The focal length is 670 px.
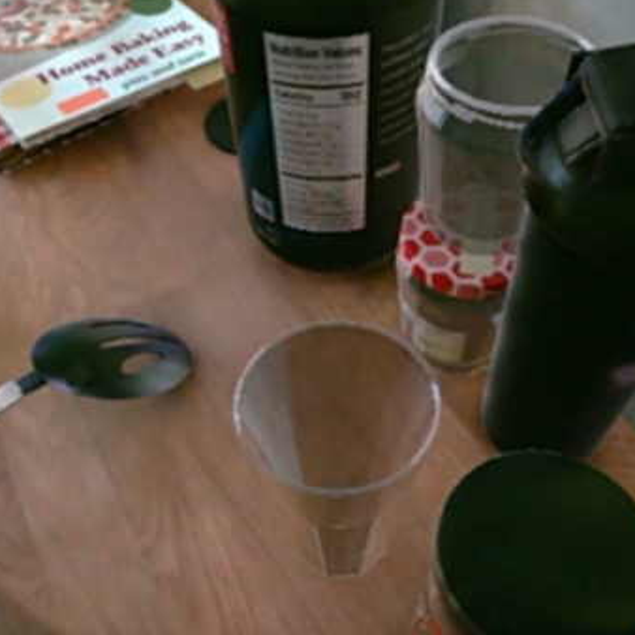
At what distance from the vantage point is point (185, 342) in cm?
46.2

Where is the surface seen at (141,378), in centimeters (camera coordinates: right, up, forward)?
(-10.6, -3.8, 40.8)

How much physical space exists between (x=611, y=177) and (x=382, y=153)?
19.7cm

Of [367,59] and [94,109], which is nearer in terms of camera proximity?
[367,59]

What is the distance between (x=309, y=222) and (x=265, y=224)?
39 mm

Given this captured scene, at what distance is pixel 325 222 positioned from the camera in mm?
451

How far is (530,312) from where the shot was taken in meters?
0.305

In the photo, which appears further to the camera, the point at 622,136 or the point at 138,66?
the point at 138,66

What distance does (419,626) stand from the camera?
26.1 centimetres

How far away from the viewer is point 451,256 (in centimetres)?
37.4

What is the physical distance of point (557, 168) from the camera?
0.254 m

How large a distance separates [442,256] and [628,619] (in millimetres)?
225

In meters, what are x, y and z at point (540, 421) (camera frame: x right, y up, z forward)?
(0.117, -0.055, 0.349)

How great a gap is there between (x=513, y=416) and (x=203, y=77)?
421 mm

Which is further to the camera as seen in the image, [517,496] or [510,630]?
[517,496]

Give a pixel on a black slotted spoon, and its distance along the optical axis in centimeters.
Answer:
(81, 357), 39.2 centimeters

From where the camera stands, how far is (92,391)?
1.266 feet

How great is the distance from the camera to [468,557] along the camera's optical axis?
198 millimetres
